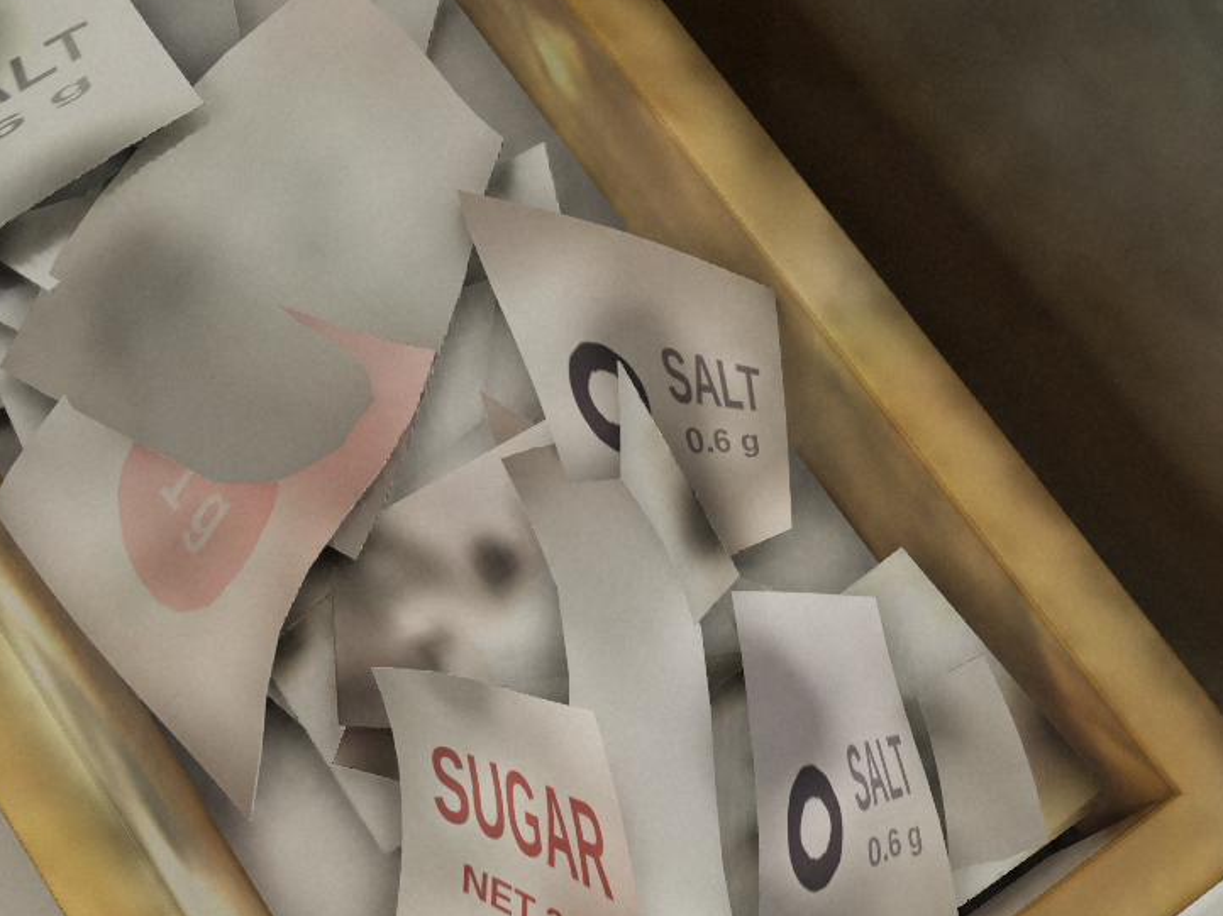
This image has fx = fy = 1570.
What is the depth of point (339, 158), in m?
0.155
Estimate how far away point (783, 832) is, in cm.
13.7
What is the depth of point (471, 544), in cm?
15.4
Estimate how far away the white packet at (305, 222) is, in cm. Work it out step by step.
True span ≈ 4.9 cm
Opposite edges: (176, 463), (406, 34)
Span in pixels = √((406 - 176)² + (463 - 34)²) = 487 px
Depth = focal length × true span / span in pixels = 1570 × 4.9 / 487 = 15.8 cm
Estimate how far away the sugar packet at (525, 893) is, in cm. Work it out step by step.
True span ≈ 2.1 cm
Opposite edges: (398, 903), (635, 886)
Span in pixels = √((635 - 398)² + (903 - 886)²) = 238 px
Depth = focal length × true span / span in pixels = 1570 × 2.1 / 238 = 13.9 cm
